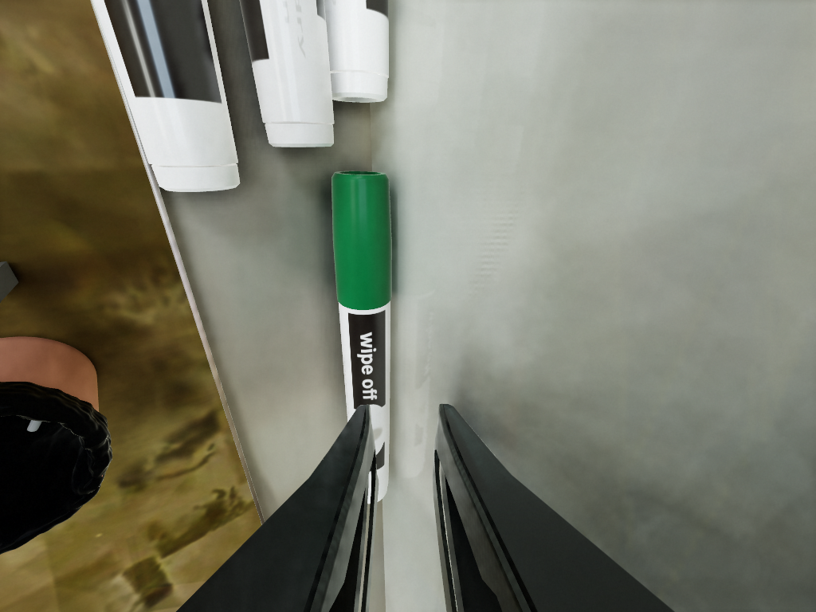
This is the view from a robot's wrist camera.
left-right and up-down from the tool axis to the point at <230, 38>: Left 4 centimetres, then up 9 centimetres.
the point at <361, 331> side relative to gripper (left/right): Left.
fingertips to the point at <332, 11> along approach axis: 2 centimetres.
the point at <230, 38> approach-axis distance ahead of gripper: 2 centimetres.
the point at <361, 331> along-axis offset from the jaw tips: 2 centimetres.
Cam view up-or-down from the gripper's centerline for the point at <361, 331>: Up.
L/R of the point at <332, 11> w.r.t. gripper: Left.
